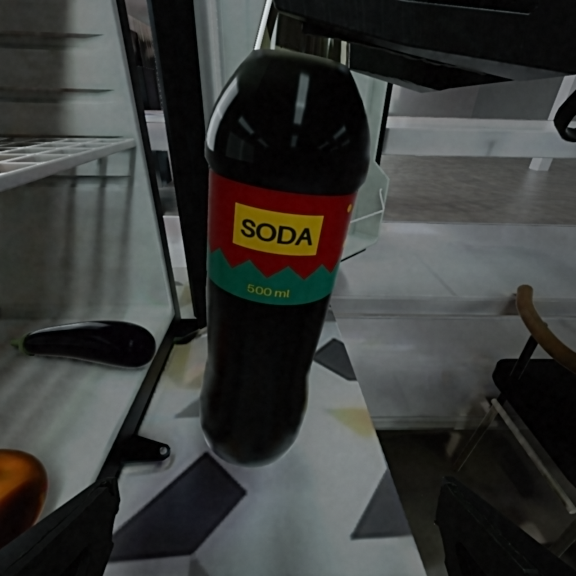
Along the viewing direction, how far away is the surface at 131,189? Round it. 35 centimeters.
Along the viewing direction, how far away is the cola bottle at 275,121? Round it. 10 centimeters.
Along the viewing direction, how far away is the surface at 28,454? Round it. 21 centimeters.
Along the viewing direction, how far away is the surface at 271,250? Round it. 11 centimeters.
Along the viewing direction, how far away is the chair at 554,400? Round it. 78 centimeters.
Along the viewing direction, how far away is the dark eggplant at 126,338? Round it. 32 centimeters.
